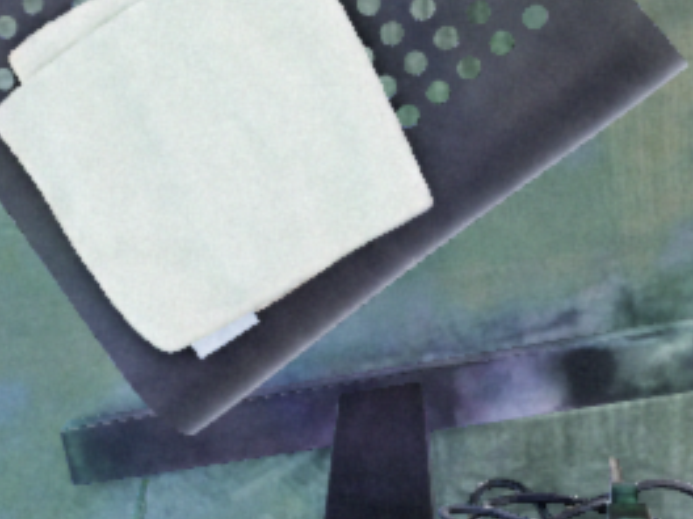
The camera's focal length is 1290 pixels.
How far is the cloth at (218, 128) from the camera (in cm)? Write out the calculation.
True span ~ 20.9 cm
Edges: (65, 230), (357, 36)
Apparent span = sqrt((357 - 65)**2 + (230 - 36)**2) = 351 px
Depth = focal length * true span / apparent span = 1290 * 20.9 / 351 = 76.8 cm
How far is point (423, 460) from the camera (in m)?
0.98
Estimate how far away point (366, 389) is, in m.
1.18
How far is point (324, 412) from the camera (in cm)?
119.3
